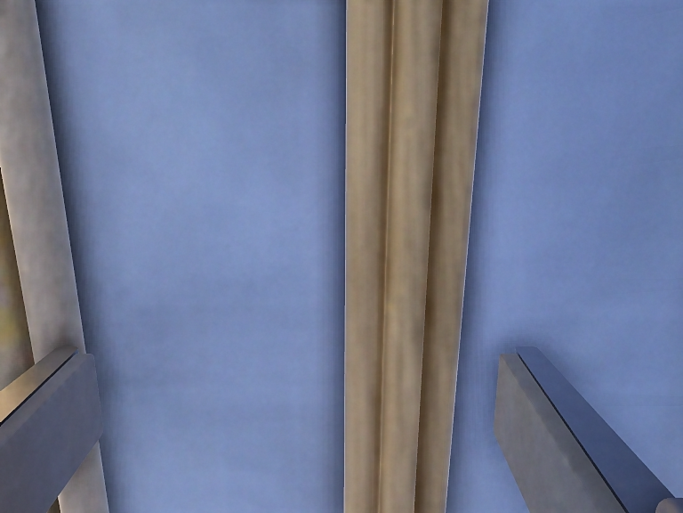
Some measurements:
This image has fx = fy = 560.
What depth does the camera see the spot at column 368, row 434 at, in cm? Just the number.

11.5

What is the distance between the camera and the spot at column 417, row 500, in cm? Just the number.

12.1

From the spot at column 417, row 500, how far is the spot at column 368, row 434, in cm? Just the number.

2.1

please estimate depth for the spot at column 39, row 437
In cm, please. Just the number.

8.7

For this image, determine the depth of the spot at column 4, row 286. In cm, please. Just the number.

10.5

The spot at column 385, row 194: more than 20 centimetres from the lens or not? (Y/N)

N

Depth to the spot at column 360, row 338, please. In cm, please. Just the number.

10.9

